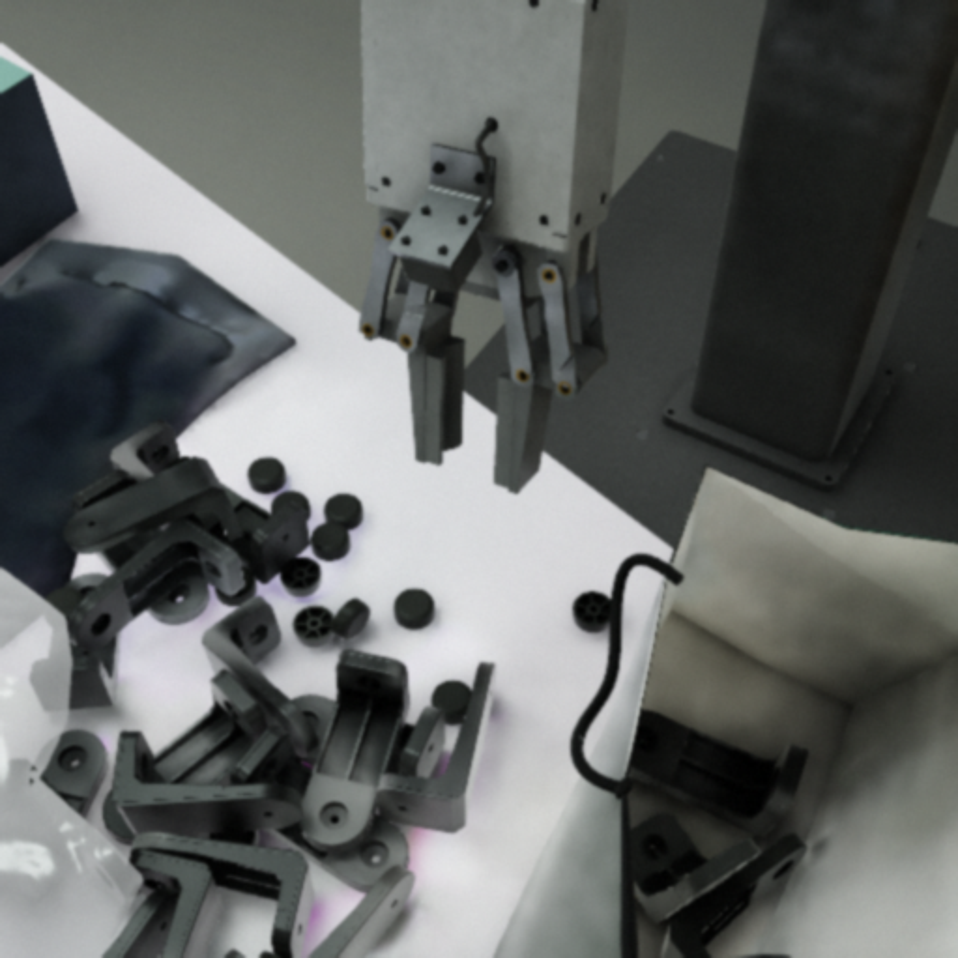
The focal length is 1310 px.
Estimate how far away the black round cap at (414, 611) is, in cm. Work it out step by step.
True size: about 2.4 cm
Edge pixels: (414, 587), (414, 630)
Size in the image = 630 - 587 = 43 px
Distance from the camera = focal length * true size / size in the image = 1310 * 2.4 / 43 = 73.1 cm
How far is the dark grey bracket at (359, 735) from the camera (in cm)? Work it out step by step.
True size: about 9.4 cm
Edge pixels: (331, 853), (379, 656)
Size in the image = sqrt((379 - 331)^2 + (853 - 656)^2) = 203 px
Distance from the camera = focal length * true size / size in the image = 1310 * 9.4 / 203 = 60.7 cm
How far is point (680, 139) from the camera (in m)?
1.544
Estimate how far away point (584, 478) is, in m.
1.207
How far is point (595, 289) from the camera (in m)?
0.533
